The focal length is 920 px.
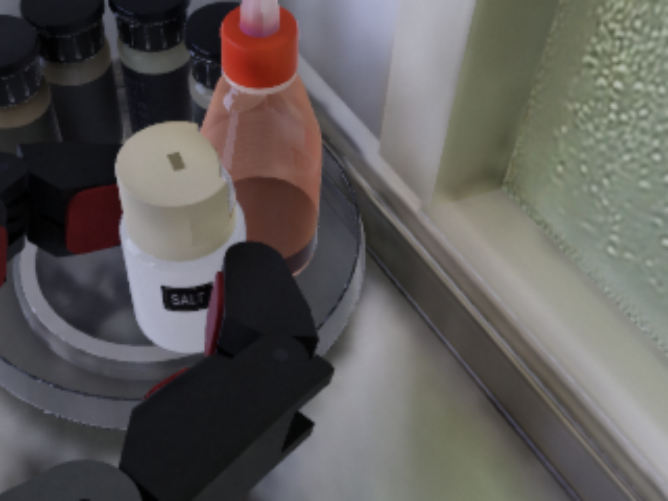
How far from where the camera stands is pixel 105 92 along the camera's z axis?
475 mm

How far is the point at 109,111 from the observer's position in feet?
1.593

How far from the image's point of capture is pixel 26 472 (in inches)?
16.21

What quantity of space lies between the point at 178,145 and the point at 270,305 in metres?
0.074

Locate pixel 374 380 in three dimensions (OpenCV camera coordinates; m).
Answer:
(0.020, 0.065, 0.456)

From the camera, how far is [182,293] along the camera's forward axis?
37.9 cm

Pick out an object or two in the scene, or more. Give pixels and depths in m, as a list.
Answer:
- beige cap [178,188]: 0.348 m

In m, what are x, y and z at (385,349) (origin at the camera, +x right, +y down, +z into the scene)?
(0.026, 0.051, 0.468)

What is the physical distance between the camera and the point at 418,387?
455 millimetres

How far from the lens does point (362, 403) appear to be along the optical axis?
447 millimetres

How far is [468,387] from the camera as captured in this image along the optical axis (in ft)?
1.500

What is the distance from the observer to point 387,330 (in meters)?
0.476
